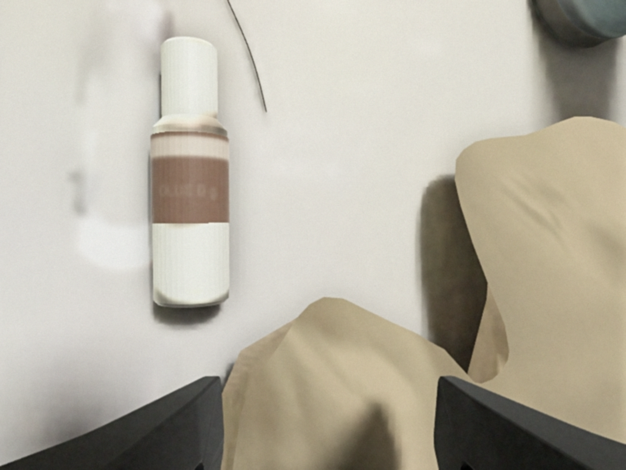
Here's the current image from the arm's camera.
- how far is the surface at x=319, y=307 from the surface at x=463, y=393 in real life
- 49 mm
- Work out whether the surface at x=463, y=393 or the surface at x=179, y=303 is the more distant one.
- The surface at x=179, y=303
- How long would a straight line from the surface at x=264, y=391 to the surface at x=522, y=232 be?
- 82 mm
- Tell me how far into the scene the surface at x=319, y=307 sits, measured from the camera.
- 112 mm
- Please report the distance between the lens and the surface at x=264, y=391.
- 107 mm
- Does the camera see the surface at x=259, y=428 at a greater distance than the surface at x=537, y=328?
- No
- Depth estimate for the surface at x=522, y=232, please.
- 132 mm
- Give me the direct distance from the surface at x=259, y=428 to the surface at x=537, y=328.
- 77 mm
